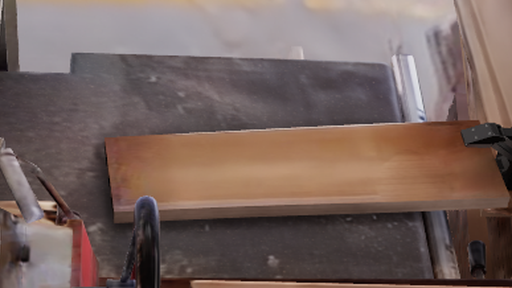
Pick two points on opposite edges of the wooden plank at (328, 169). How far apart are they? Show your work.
True size ≈ 53.3 cm
Opposite edges: (108, 179), (495, 163)
Size in pixels = sqrt((495 - 108)^2 + (179 - 163)^2) = 387 px
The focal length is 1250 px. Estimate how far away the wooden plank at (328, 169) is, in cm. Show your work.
Distance = focal length * true size / size in pixels = 1250 * 53.3 / 387 = 172.2 cm
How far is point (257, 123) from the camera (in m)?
1.76
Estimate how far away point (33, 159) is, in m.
1.67
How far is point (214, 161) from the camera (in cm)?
167.8
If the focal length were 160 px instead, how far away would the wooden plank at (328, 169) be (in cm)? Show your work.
Distance = focal length * true size / size in pixels = 160 * 53.3 / 387 = 22.0 cm
